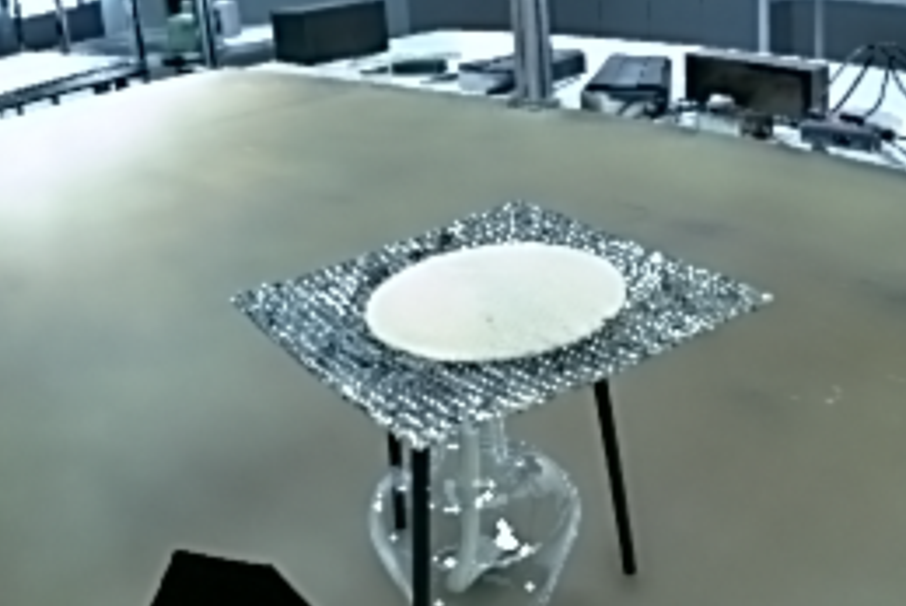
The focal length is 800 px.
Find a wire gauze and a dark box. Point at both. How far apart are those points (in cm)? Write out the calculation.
Wire gauze: pixel (498, 313), depth: about 23.5 cm
Dark box: pixel (309, 29), depth: about 190.0 cm
Gap across the image: about 68.0 cm
Depth gap = 190.0 - 23.5 = 166.5 cm
Distance = sqrt(gap across the image^2 + depth gap^2) = sqrt(68.0^2 + 166.5^2) = 179.9 cm
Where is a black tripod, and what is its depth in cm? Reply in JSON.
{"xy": [418, 548], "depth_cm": 22.1}
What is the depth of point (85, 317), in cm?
59.6
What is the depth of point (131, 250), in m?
0.734
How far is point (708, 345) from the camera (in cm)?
46.9
